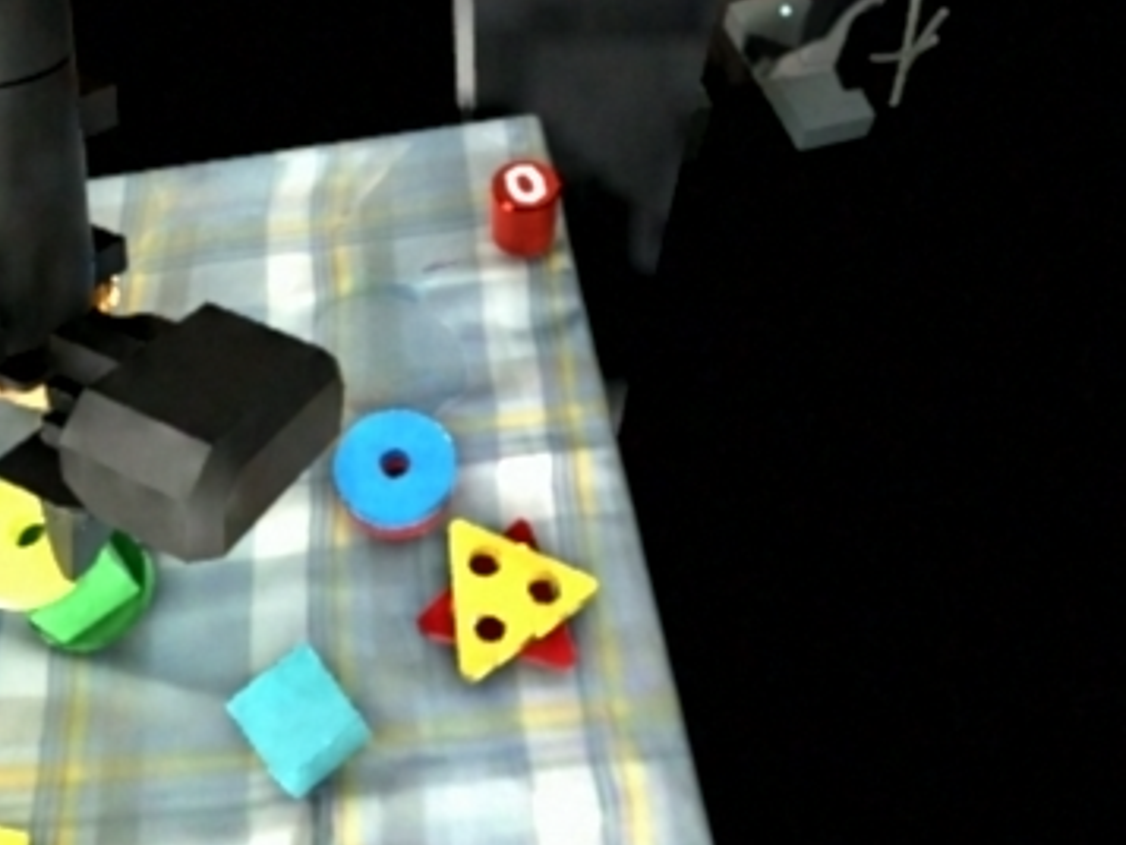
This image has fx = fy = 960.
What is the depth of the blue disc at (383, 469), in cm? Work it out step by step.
Actual span ≈ 4.4 cm
Endpoints: (334, 469), (457, 469)
Apparent span = 457 - 334 = 123 px
Distance = focal length * actual span / apparent span = 960 * 4.4 / 123 = 34.3 cm
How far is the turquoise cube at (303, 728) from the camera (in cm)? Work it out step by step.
Actual span ≈ 3.8 cm
Endpoints: (263, 675), (333, 769)
Apparent span = sqrt((333 - 263)^2 + (769 - 675)^2) = 117 px
Distance = focal length * actual span / apparent span = 960 * 3.8 / 117 = 31.2 cm
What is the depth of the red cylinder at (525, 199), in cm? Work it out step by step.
Actual span ≈ 4.0 cm
Endpoints: (525, 160), (525, 258)
Apparent span = 258 - 160 = 98 px
Distance = focal length * actual span / apparent span = 960 * 4.0 / 98 = 39.2 cm
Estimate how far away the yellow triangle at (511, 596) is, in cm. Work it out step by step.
Actual span ≈ 4.6 cm
Endpoints: (457, 601), (595, 590)
Apparent span = sqrt((595 - 457)^2 + (601 - 590)^2) = 138 px
Distance = focal length * actual span / apparent span = 960 * 4.6 / 138 = 32.0 cm
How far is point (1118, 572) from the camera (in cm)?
106.9
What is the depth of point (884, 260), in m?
1.307
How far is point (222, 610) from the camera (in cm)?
33.8
